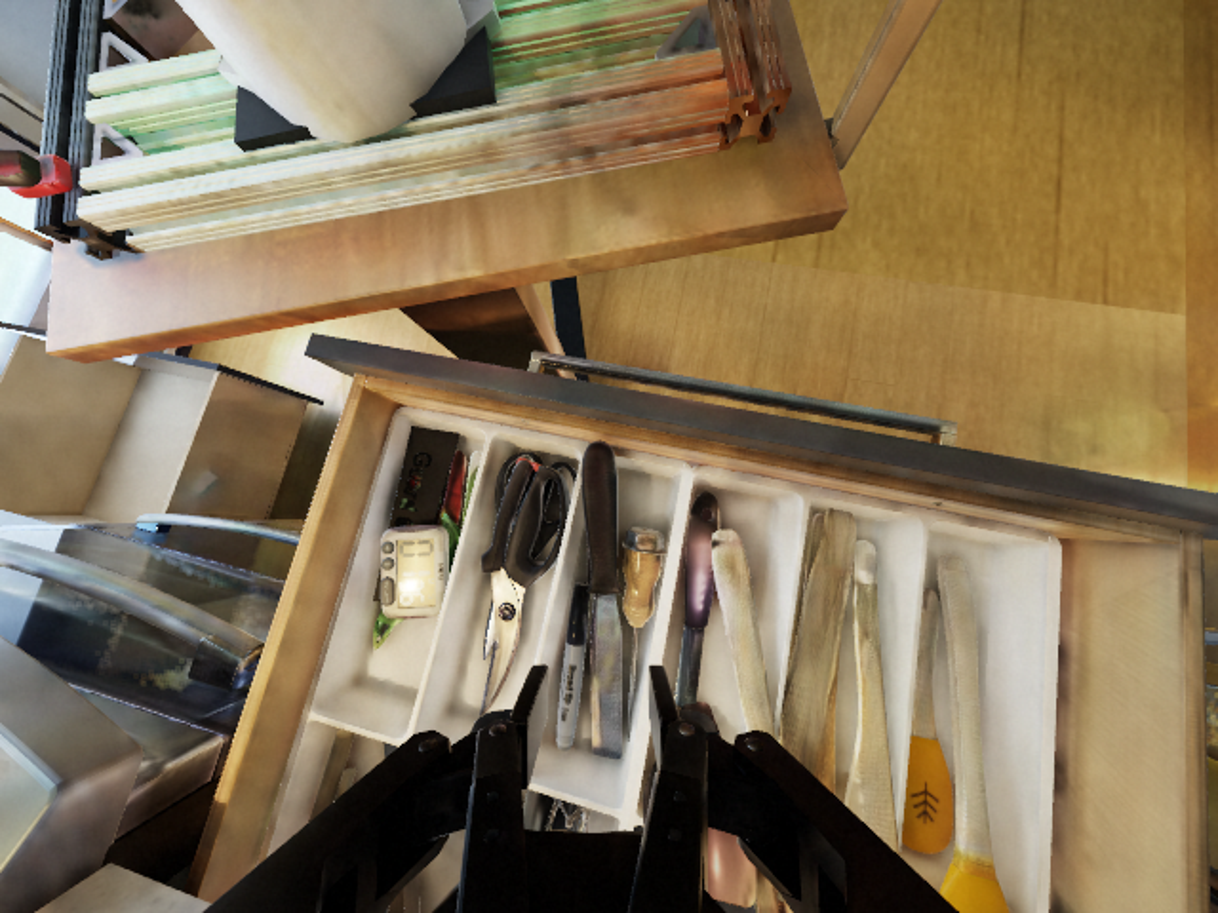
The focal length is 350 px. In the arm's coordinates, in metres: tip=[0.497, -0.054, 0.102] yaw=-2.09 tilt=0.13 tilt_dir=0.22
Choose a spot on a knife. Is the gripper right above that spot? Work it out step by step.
Knife: at (606, 655)
Where the gripper would land: (620, 591)
Error right in the picture ≈ -0.012 m
Error up in the picture ≈ -0.049 m
Picture right, in the arm's axes = (cos(yaw), sin(yaw)) = (cos(-2.09), sin(-2.09)) = (-0.496, -0.868)
Picture up, in the arm's axes = (-sin(yaw), cos(yaw)) = (0.868, -0.496)
Move = error right × picture right + error up × picture up = -0.012 × (-0.496, -0.868) + (-0.049) × (0.868, -0.496) = (-0.037, 0.035) m
Goal = tip + move = (0.497, -0.054) + (-0.037, 0.035) = (0.460, -0.019) m
Length of the move = √((-0.037)² + 0.035²) = 0.051 m
Lined up (within 0.02 m)? 0.051 ≥ 0.02, so no
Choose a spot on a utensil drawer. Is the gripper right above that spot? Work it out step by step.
Utensil drawer: at (1159, 777)
Where the gripper would land: (620, 591)
Error right in the picture ≈ 0.341 m
Error up in the picture ≈ -0.089 m
Picture right, in the arm's axes = (cos(yaw), sin(yaw)) = (cos(-2.09), sin(-2.09)) = (-0.496, -0.868)
Picture up, in the arm's axes = (-sin(yaw), cos(yaw)) = (0.868, -0.496)
Move = error right × picture right + error up × picture up = 0.341 × (-0.496, -0.868) + (-0.089) × (0.868, -0.496) = (-0.246, -0.252) m
Goal = tip + move = (0.497, -0.054) + (-0.246, -0.252) = (0.251, -0.306) m
Length of the move = √((-0.246)² + (-0.252)²) = 0.352 m
Lined up (within 0.02 m)? 0.352 ≥ 0.02, so no
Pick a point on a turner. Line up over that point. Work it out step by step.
Turner: at (695, 640)
Where the gripper would land: (620, 591)
Error right in the picture ≈ 0.067 m
Error up in the picture ≈ -0.039 m
Picture right, in the arm's axes = (cos(yaw), sin(yaw)) = (cos(-2.09), sin(-2.09)) = (-0.496, -0.868)
Picture up, in the arm's axes = (-sin(yaw), cos(yaw)) = (0.868, -0.496)
Move = error right × picture right + error up × picture up = 0.067 × (-0.496, -0.868) + (-0.039) × (0.868, -0.496) = (-0.067, -0.039) m
Goal = tip + move = (0.497, -0.054) + (-0.067, -0.039) = (0.430, -0.093) m
Length of the move = √((-0.067)² + (-0.039)²) = 0.078 m
Lined up to begin with (within 0.02 m)? 0.078 ≥ 0.02, so no
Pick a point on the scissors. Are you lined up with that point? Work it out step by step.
Scissors: at (522, 569)
Where the gripper would land: (620, 591)
Error right in the picture ≈ -0.089 m
Error up in the picture ≈ 0.023 m
Picture right, in the arm's axes = (cos(yaw), sin(yaw)) = (cos(-2.09), sin(-2.09)) = (-0.496, -0.868)
Picture up, in the arm's axes = (-sin(yaw), cos(yaw)) = (0.868, -0.496)
Move = error right × picture right + error up × picture up = -0.089 × (-0.496, -0.868) + 0.023 × (0.868, -0.496) = (0.064, 0.066) m
Goal = tip + move = (0.497, -0.054) + (0.064, 0.066) = (0.561, 0.012) m
Length of the move = √(0.064² + 0.066²) = 0.092 m
Lined up (within 0.02 m)? 0.092 ≥ 0.02, so no
